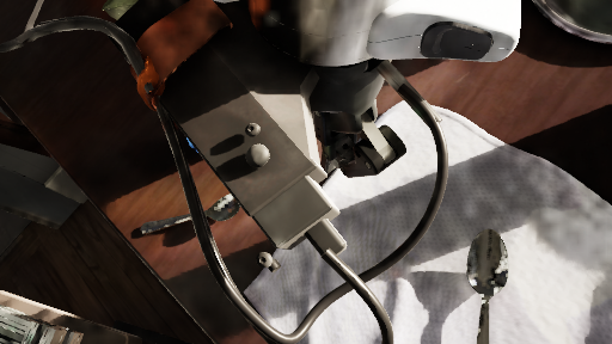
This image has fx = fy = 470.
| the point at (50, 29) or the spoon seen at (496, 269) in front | The point at (50, 29) |
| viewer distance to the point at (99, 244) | 152.5 cm |
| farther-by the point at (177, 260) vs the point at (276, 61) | 28.1 cm |
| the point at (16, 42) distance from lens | 28.1 cm |
